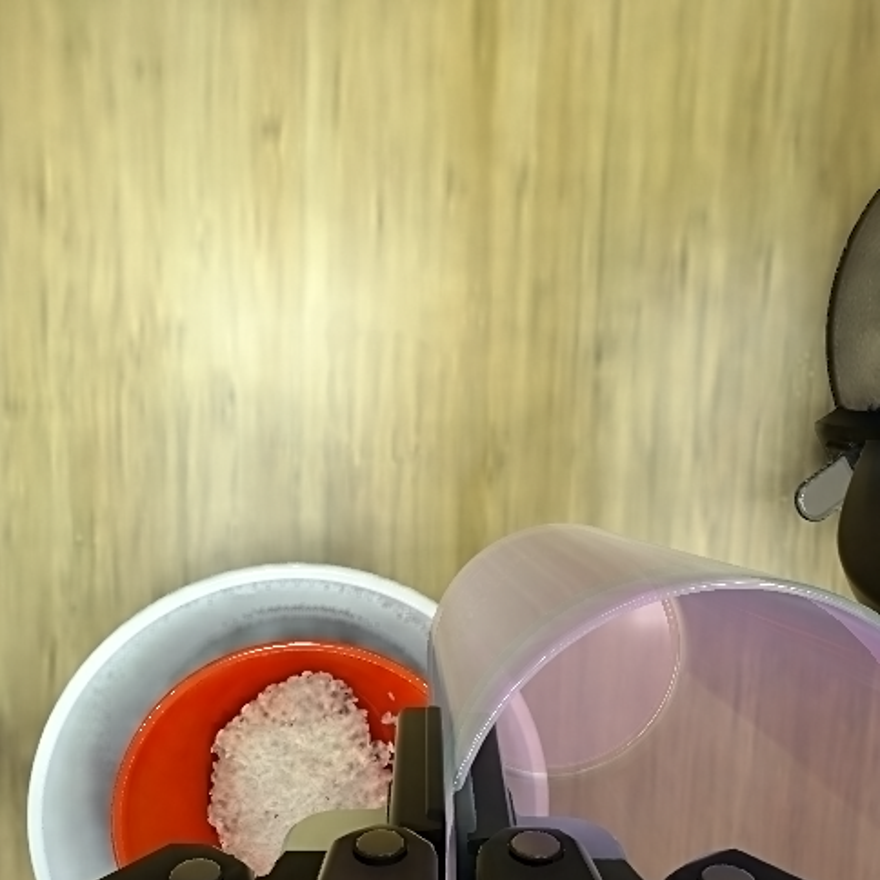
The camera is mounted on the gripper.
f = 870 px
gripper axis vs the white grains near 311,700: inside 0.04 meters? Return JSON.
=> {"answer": false}
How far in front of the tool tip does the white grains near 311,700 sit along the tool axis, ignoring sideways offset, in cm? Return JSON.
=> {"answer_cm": 15.6}
